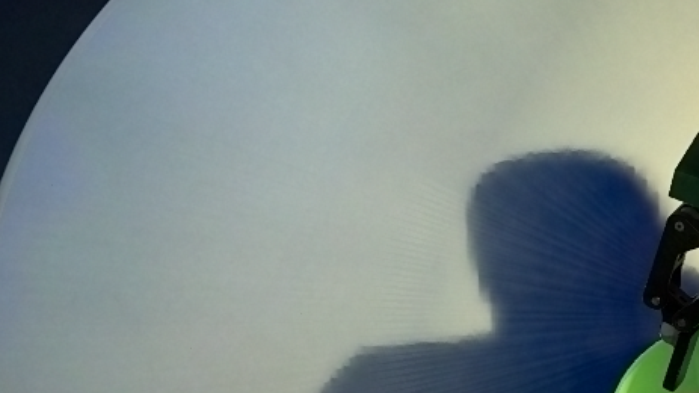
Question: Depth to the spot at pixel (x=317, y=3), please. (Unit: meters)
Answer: 2.58 m

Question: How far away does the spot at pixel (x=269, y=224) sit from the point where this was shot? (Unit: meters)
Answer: 2.48 m

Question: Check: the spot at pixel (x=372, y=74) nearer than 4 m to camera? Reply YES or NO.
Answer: YES

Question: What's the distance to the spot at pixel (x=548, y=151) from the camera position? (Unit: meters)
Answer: 2.51 m

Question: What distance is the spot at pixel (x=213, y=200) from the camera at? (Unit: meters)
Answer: 2.49 m

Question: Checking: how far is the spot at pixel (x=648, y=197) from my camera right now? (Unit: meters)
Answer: 2.49 m

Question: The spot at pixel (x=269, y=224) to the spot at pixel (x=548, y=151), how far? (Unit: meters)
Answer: 0.18 m

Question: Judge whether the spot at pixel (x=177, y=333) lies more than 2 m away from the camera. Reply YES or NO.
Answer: YES

